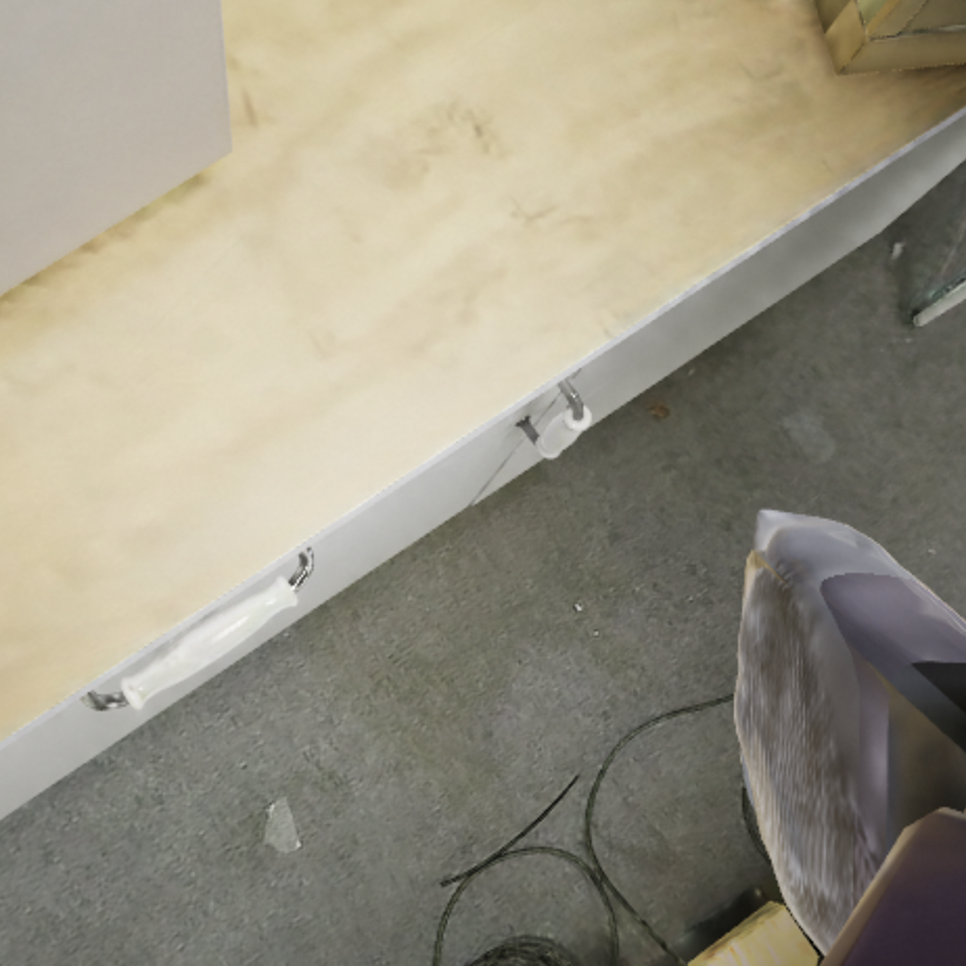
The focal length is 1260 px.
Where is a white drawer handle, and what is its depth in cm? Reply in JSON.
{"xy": [247, 617], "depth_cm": 64.9}
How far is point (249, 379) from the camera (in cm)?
60.7
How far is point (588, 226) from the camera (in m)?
0.64
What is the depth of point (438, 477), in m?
0.93
